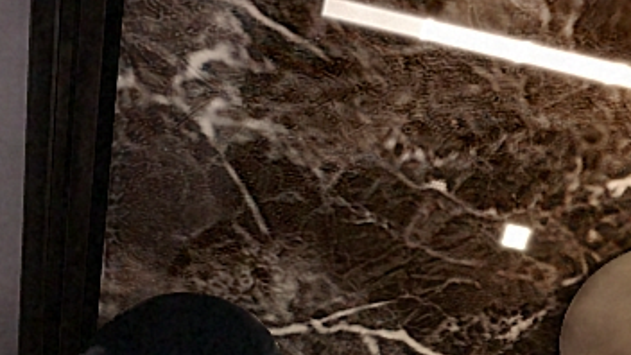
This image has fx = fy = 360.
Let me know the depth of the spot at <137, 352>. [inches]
approximately 3.8 in

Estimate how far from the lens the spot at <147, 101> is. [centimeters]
approximately 17.4 cm

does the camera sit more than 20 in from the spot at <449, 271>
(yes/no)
no

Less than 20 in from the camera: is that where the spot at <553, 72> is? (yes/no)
yes

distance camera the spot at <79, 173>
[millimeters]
approximately 213 mm

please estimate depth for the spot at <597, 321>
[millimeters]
approximately 173 mm

